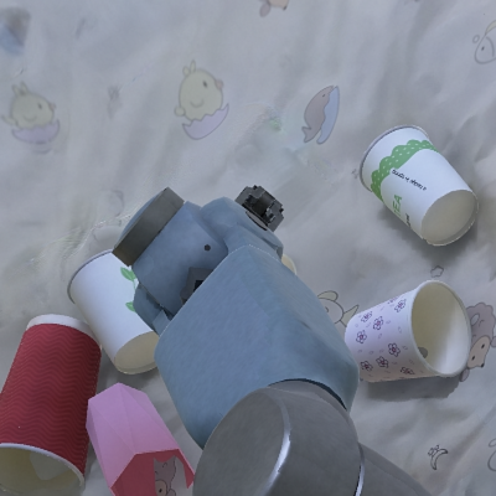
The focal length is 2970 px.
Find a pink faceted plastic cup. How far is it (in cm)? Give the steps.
Location: (110, 413)
Endpoints: (101, 392), (154, 485)
Apparent size = √((154 - 101)² + (485 - 392)²) = 107 px
Real size ≈ 8.5 cm
Depth = focal length × real size / apparent size = 2970 × 8.5 / 107 = 235.9 cm
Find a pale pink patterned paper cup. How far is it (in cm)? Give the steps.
Location: (442, 326)
Endpoints: (392, 299), (429, 376)
Apparent size = √((429 - 392)² + (376 - 299)²) = 85 px
Real size ≈ 6.4 cm
Depth = focal length × real size / apparent size = 2970 × 6.4 / 85 = 223.6 cm
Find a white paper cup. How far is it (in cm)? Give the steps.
Location: (383, 166)
Endpoints: (374, 139), (466, 231)
Apparent size = √((466 - 374)² + (231 - 139)²) = 130 px
Real size ≈ 10.0 cm
Depth = focal length × real size / apparent size = 2970 × 10.0 / 130 = 228.5 cm
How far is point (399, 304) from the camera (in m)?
2.181
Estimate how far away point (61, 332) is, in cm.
237.1
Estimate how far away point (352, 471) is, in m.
1.592
